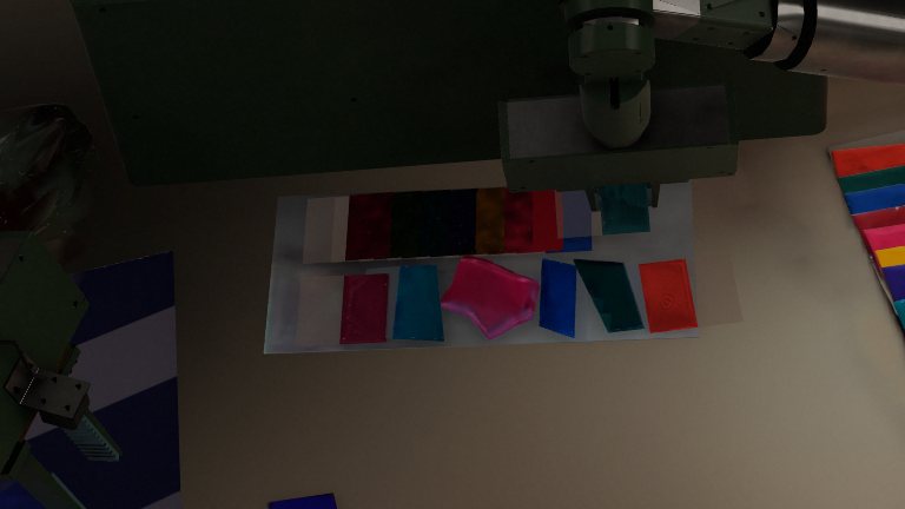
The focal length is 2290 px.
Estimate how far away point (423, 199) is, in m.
1.706
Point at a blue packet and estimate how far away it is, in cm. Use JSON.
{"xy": [416, 311], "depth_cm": 164.2}
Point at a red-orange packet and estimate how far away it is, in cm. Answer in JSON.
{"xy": [693, 291], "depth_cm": 163.1}
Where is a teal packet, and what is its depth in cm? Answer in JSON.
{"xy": [599, 281], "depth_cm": 163.7}
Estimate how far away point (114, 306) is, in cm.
168.0
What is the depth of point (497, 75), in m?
1.588
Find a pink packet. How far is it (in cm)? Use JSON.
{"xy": [488, 291], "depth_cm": 163.5}
